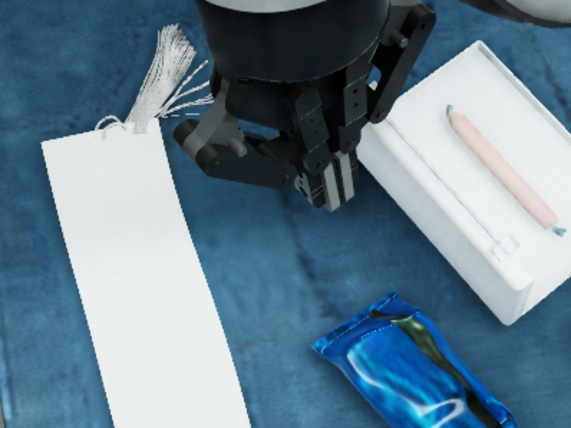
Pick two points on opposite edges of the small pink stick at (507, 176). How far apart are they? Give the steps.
True span ≈ 9.6 cm
Endpoints: (446, 109), (562, 235)
Span in the image = √((562 − 446)² + (235 − 109)²) = 171 px
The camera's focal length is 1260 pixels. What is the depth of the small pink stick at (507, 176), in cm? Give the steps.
Distance = focal length × true span / span in the image = 1260 × 9.6 / 171 = 70.7 cm
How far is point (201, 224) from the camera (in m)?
0.70
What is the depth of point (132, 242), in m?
0.69
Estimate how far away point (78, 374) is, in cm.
65.9
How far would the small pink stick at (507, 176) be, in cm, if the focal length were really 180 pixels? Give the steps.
Distance = focal length × true span / span in the image = 180 × 9.6 / 171 = 10.1 cm
